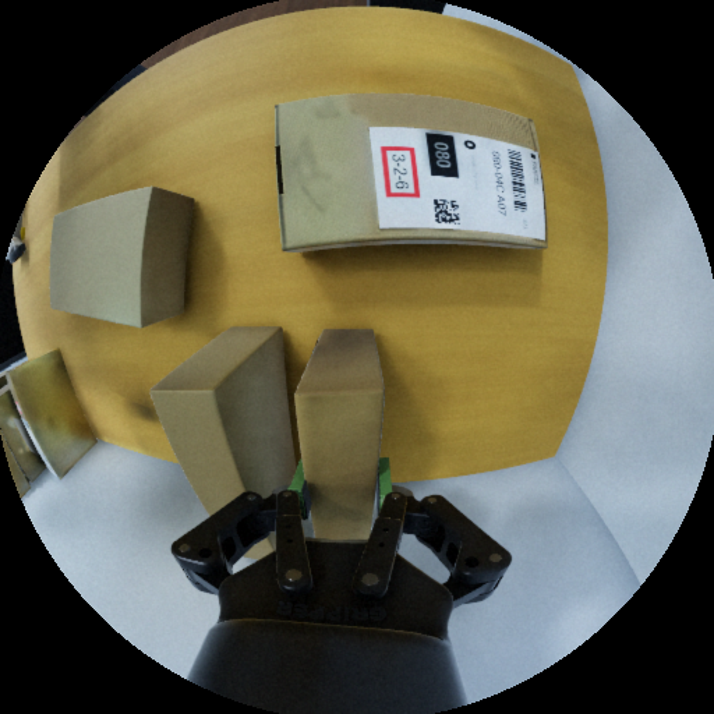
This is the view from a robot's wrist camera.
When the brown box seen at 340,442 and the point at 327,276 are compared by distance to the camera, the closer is the brown box seen at 340,442.
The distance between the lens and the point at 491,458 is 277 mm.
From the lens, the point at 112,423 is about 278 mm away.
